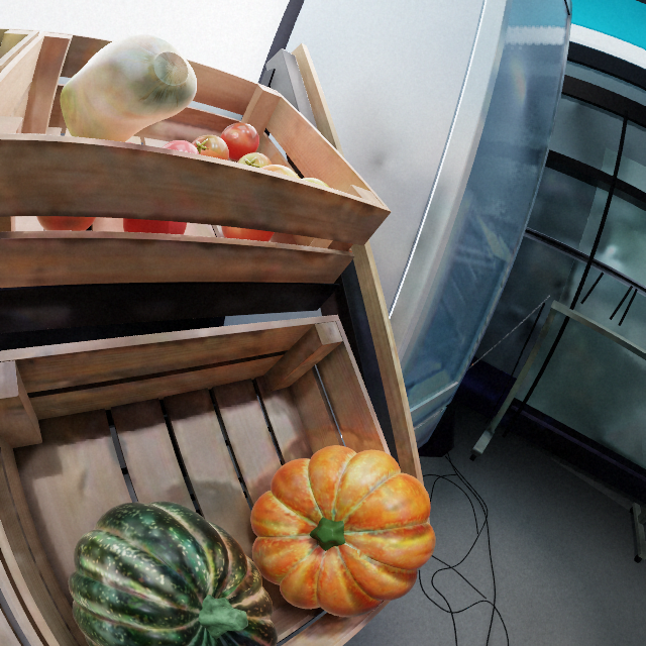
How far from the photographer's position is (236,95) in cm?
47.8

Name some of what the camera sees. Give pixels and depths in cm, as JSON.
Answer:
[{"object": "large orange pumpkin", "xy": [327, 553], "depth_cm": 27.9}]

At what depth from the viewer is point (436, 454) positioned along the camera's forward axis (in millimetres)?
1302

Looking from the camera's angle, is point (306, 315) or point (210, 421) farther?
point (306, 315)

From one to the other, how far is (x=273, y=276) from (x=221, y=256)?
8.1 cm

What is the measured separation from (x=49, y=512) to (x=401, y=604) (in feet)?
2.78

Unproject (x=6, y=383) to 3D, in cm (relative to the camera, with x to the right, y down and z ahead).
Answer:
(-23.5, 4.5, 16.8)

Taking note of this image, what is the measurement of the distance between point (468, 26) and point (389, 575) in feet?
2.78

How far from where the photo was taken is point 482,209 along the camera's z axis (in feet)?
2.07

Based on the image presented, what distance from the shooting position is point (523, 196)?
810 mm

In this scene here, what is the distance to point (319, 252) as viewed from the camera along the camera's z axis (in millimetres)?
385

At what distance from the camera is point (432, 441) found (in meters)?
1.30

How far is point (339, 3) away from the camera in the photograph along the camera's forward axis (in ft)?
2.01

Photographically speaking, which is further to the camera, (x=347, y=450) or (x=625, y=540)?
(x=625, y=540)

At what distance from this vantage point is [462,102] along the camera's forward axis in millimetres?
466

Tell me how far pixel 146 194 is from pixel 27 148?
9.7 cm

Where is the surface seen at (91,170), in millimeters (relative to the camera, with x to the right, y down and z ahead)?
(-151, -100, 167)
